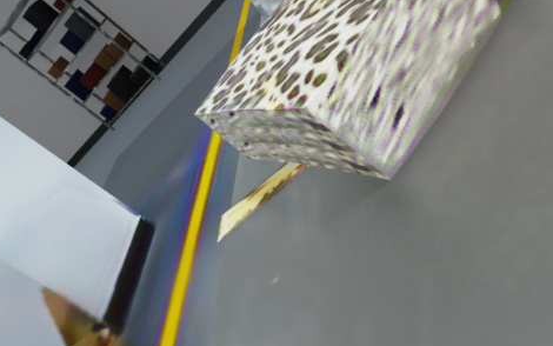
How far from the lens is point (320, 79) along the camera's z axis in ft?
0.921

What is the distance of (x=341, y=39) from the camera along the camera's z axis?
0.294 meters

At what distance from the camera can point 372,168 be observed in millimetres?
294

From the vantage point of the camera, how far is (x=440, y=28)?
295 millimetres

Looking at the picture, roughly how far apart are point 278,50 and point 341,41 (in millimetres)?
90

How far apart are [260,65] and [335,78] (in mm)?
120

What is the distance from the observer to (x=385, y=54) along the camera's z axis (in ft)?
0.926

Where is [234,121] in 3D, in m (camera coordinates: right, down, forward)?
(-0.032, -0.037, 0.386)

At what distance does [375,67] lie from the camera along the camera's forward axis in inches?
11.07

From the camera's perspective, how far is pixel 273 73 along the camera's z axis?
34.8cm

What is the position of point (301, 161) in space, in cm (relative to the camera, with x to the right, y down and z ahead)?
(1.6, -0.8, 37.7)

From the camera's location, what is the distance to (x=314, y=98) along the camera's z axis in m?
0.273

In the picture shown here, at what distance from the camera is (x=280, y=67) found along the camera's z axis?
34.5 centimetres

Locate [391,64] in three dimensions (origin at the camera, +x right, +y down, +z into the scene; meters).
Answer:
(0.058, -0.057, 0.284)
